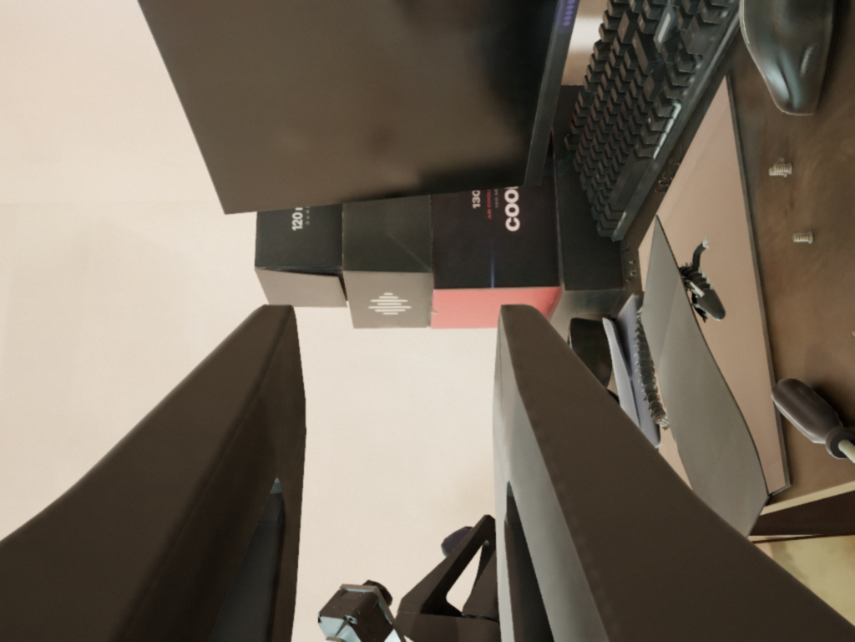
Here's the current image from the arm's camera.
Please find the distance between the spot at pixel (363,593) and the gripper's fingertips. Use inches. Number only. 16.0
